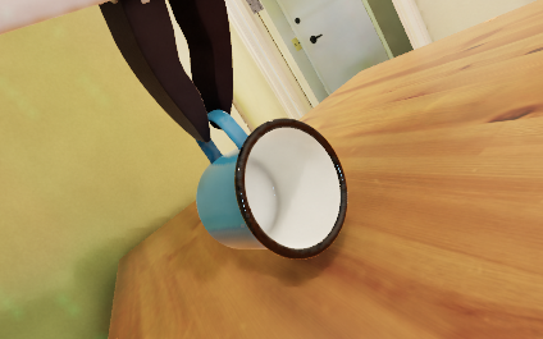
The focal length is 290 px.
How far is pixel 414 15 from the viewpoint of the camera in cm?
88.5

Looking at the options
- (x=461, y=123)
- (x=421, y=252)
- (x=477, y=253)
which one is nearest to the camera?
(x=477, y=253)

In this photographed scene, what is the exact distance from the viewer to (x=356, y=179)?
29.8 cm

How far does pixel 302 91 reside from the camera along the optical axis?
1.786 metres

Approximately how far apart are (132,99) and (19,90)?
18.2cm

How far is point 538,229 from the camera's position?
15.0 centimetres

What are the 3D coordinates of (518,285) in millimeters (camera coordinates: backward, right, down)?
(-133, 108, 51)

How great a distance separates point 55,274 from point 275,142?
1.789 feet

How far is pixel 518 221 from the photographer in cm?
15.9

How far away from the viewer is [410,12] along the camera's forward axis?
0.887m

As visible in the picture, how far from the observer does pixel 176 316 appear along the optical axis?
0.267 metres

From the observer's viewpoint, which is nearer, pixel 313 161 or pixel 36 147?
pixel 313 161

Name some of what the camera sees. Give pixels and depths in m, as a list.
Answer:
- mug (302, 218): 0.235 m

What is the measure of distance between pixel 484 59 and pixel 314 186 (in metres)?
0.315

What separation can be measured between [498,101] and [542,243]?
0.181m

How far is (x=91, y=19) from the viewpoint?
0.559 m

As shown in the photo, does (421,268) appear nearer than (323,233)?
Yes

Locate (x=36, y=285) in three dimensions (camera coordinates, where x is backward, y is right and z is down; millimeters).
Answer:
(-513, -423, 209)
